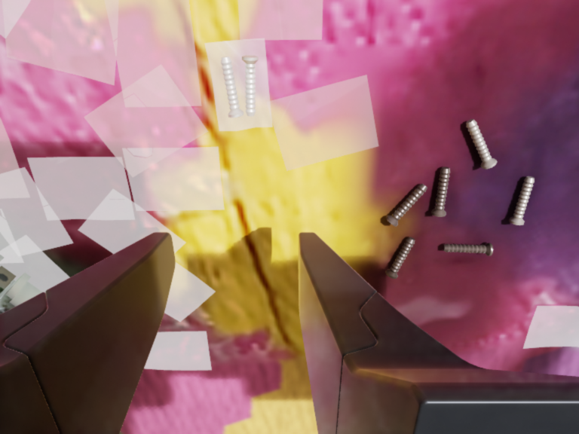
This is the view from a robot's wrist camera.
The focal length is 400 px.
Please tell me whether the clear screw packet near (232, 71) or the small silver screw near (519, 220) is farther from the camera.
the small silver screw
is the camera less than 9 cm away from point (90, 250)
no
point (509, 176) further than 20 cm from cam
no
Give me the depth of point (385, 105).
around 11.2 cm
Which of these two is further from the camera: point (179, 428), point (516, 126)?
point (179, 428)
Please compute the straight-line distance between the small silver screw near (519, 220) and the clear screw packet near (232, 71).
around 9.7 cm
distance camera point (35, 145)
around 11.8 cm
